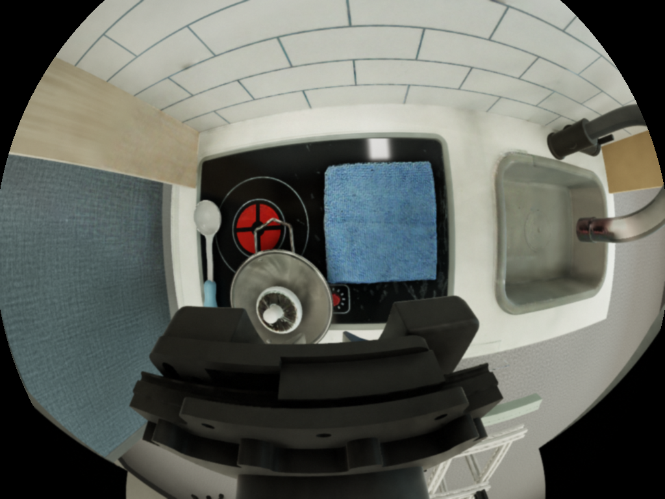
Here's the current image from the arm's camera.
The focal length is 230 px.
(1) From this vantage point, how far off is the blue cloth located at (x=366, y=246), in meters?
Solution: 0.207 m.
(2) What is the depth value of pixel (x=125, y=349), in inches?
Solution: 8.3 in.
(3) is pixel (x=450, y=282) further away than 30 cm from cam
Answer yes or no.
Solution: No.
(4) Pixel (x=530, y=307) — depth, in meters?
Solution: 0.194 m.
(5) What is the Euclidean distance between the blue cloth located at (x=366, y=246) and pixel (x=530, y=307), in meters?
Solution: 0.208 m.
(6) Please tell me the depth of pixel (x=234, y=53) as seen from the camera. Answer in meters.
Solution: 0.116 m.
